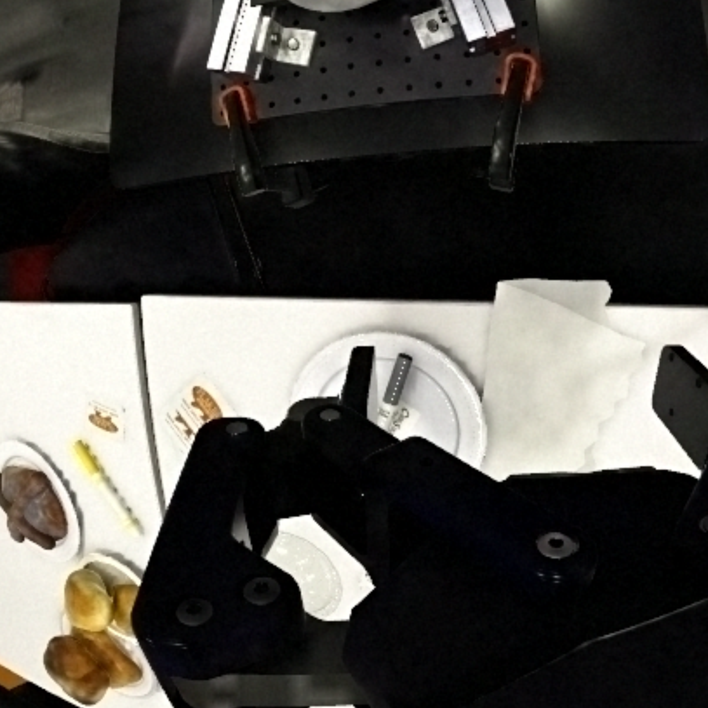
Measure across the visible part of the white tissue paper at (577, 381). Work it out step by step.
Physical size ≈ 13.0 cm
Opposite edges: (485, 379), (629, 383)
Size in pixels = √((629 - 485)² + (383 - 379)²) = 144 px
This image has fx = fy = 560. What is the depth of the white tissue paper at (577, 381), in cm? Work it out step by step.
Depth = focal length × physical size / size in pixels = 560 × 13.0 / 144 = 50.6 cm
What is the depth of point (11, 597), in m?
0.68
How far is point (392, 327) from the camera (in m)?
0.50
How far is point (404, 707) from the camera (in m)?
0.05
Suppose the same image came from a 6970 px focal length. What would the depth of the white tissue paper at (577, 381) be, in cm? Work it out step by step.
Depth = focal length × physical size / size in pixels = 6970 × 13.0 / 144 = 629.2 cm
